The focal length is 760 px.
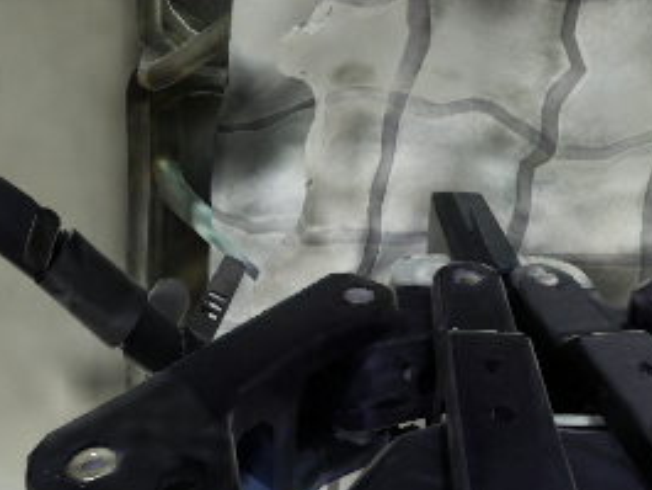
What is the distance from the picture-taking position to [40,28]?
0.21 m

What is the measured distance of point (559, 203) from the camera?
201 millimetres

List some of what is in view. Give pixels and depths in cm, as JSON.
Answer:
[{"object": "stove grate", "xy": [156, 67], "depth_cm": 18.3}]

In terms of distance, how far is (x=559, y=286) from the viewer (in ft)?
0.40

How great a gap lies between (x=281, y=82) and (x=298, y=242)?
1.75 inches

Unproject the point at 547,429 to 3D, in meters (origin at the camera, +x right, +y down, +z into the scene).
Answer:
(0.024, 0.019, 0.086)

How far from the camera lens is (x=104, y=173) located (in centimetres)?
23.8

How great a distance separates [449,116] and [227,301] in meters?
0.07

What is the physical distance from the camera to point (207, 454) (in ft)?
0.29

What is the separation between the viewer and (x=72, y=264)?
0.13m

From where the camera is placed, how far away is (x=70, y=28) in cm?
20.9

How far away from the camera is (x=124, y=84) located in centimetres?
22.1

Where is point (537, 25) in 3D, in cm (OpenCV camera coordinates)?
(5.0, -5.2, 17.1)
